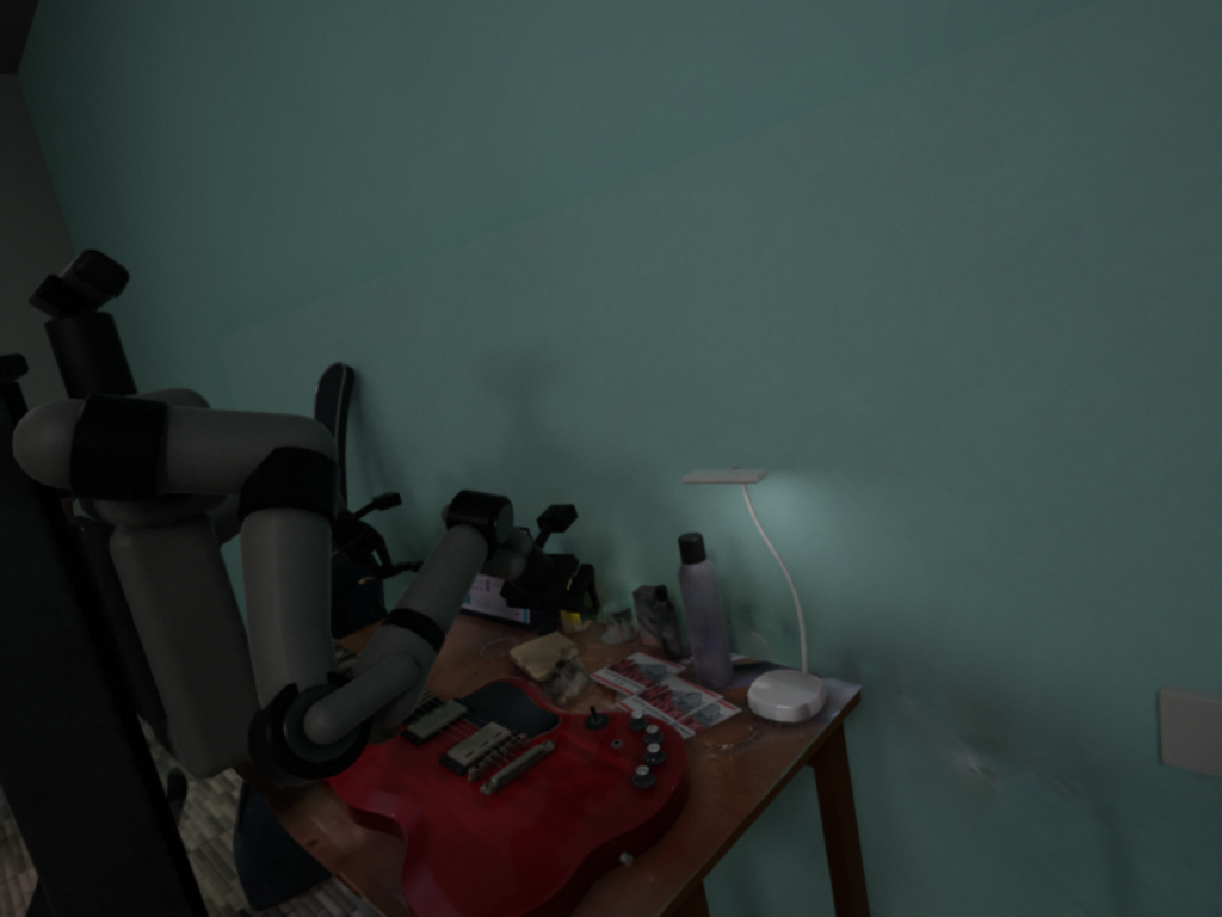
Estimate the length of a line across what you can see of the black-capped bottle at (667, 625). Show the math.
Real size ≈ 11.3 cm
Edge pixels: (659, 585), (674, 656)
Size in the image = √((674 - 659)² + (656 - 585)²) = 73 px
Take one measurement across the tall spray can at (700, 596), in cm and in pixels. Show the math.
Real size ≈ 22.1 cm
Edge pixels: (689, 532), (717, 688)
Size in the image = √((717 - 689)² + (688 - 532)²) = 158 px
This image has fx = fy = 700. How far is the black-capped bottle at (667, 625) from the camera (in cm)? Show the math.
Depth = focal length · real size / size in the image = 700 · 11.3 / 73 = 108.4 cm
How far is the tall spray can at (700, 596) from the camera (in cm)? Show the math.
Depth = focal length · real size / size in the image = 700 · 22.1 / 158 = 97.9 cm
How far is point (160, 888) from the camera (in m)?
0.74
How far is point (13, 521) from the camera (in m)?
0.65
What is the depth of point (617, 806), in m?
0.71
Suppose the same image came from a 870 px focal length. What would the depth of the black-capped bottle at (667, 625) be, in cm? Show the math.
Depth = focal length · real size / size in the image = 870 · 11.3 / 73 = 134.7 cm
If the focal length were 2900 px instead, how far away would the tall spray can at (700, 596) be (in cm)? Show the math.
Depth = focal length · real size / size in the image = 2900 · 22.1 / 158 = 405.6 cm
